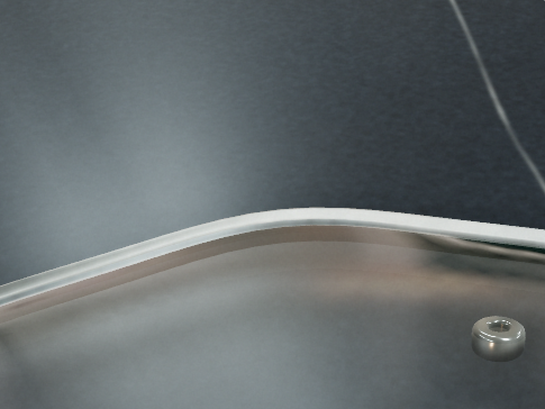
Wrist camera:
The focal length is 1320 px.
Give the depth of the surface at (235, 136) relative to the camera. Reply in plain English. Depth: 0.317 m.
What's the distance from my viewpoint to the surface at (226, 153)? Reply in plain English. Roughly 0.311 m.
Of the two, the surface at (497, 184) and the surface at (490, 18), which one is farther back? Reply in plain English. The surface at (490, 18) is farther.
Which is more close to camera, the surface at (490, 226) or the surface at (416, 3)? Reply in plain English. The surface at (490, 226) sits closer.
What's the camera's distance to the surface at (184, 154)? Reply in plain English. The depth is 0.312 m.
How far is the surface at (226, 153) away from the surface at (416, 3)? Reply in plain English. Just about 0.085 m.
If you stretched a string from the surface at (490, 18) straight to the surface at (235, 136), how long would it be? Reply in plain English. About 0.084 m.
